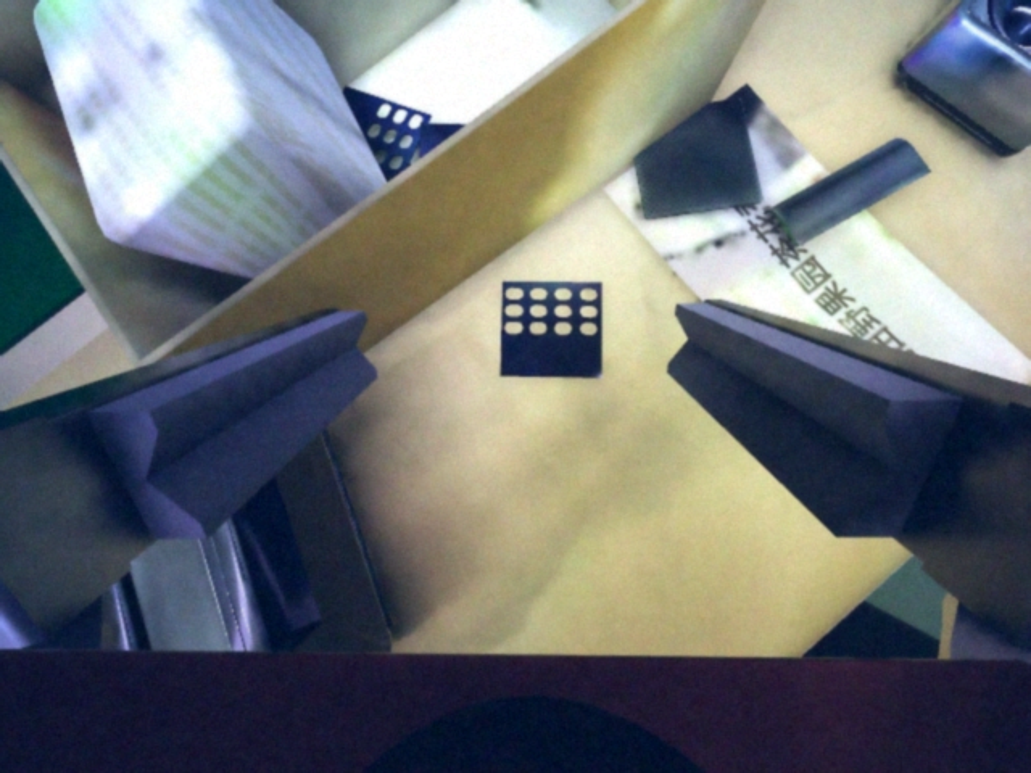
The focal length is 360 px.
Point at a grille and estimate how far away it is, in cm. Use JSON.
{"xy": [714, 181], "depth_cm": 17.0}
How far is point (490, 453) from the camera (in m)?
0.17
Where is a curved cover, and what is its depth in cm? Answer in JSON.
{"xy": [861, 189], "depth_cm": 16.4}
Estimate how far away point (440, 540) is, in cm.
16.2
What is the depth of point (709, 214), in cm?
17.2
